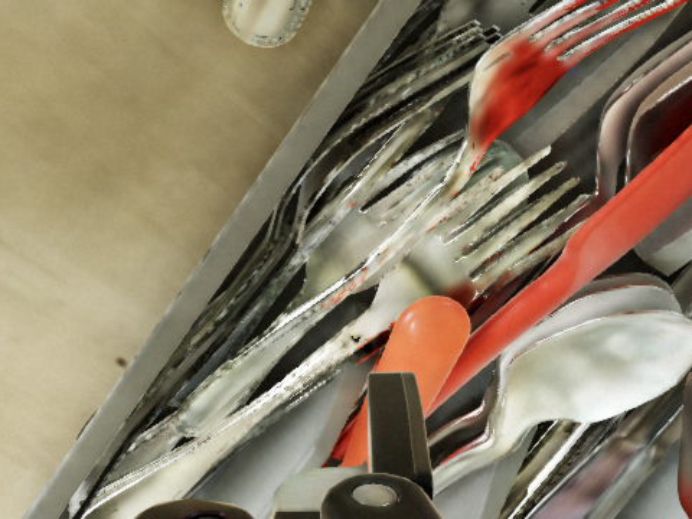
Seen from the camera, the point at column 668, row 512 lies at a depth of 373 mm.
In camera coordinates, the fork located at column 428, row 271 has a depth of 335 mm.
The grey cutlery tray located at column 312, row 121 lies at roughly 283 mm from the camera.
